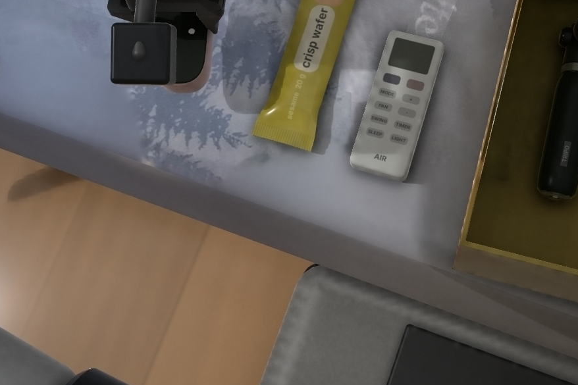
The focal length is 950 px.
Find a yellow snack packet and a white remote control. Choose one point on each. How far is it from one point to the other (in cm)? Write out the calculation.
Yellow snack packet: pixel (327, 4), depth ≈ 79.6 cm
White remote control: pixel (400, 129), depth ≈ 75.5 cm
Offset across the image ≈ 11.9 cm
Depth offset = 79.6 - 75.5 = 4.1 cm
Distance = √(offset across the image² + depth offset²) = √(11.9² + 4.1²) = 12.6 cm
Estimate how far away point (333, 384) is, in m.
1.05
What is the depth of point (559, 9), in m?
0.78
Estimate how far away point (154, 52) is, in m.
0.64
